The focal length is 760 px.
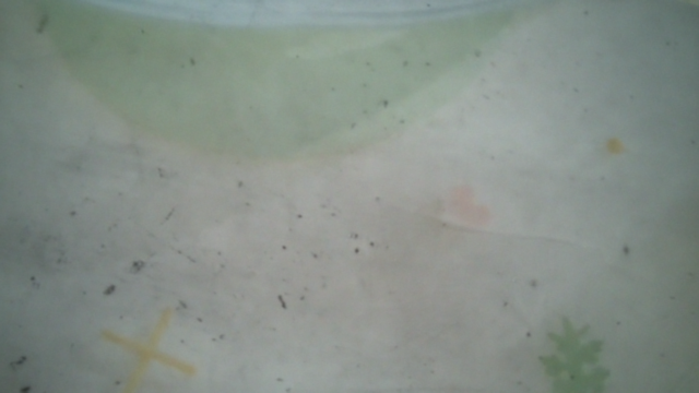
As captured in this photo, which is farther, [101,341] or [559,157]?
[559,157]

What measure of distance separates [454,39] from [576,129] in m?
0.06

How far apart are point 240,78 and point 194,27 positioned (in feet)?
0.09

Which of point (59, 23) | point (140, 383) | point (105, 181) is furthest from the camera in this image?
point (59, 23)

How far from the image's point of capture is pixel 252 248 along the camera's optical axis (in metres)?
0.26

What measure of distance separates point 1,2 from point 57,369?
0.466 feet

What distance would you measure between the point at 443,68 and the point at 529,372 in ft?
0.37

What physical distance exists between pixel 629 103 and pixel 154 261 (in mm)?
181

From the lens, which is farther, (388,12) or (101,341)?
(388,12)

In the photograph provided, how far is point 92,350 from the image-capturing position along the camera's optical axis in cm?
24.8

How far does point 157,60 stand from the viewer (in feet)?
0.93

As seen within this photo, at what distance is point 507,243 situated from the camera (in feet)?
0.86

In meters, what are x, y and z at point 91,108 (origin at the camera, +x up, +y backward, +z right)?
(0.032, -0.276, -0.094)

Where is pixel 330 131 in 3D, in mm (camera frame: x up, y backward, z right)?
(23, -275, -7)

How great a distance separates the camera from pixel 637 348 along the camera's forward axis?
0.25 meters

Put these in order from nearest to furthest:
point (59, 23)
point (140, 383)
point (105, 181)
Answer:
point (140, 383), point (105, 181), point (59, 23)

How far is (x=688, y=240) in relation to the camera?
0.27 m

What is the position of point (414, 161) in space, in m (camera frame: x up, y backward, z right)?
(0.013, -0.272, 0.023)

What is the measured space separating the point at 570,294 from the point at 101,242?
0.527ft

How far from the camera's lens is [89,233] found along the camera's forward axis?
261 mm

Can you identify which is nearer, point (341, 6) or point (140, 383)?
point (140, 383)

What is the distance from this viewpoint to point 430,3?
0.29m

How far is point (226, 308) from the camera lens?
0.25m
